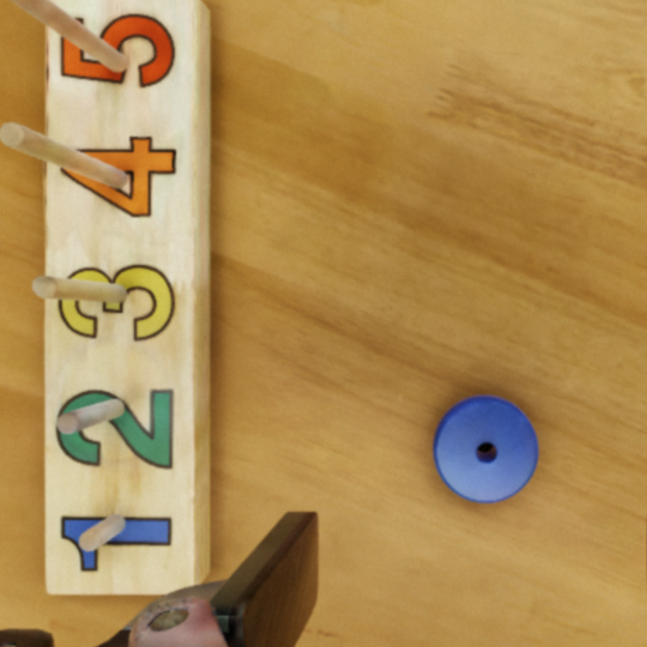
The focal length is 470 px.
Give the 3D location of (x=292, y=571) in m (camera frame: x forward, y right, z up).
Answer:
(0.101, -0.002, -0.048)

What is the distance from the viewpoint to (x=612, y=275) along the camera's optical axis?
0.15 m

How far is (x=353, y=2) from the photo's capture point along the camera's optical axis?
0.589 ft

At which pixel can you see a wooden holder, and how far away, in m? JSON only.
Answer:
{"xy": [145, 320], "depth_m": 0.196}

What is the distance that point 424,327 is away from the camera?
17.6 cm

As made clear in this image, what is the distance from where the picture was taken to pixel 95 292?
0.18 metres

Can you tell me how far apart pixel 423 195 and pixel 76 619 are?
20.9 cm

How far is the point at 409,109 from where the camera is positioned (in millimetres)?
174

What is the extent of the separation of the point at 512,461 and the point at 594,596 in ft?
0.21

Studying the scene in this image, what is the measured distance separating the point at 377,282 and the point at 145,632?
128mm

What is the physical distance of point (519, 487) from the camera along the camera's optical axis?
0.512ft

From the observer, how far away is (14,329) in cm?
22.6

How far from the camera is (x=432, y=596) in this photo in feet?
0.59

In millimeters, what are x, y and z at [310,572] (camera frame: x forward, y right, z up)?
(111, 2, -54)

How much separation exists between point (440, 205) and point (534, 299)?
0.05 meters
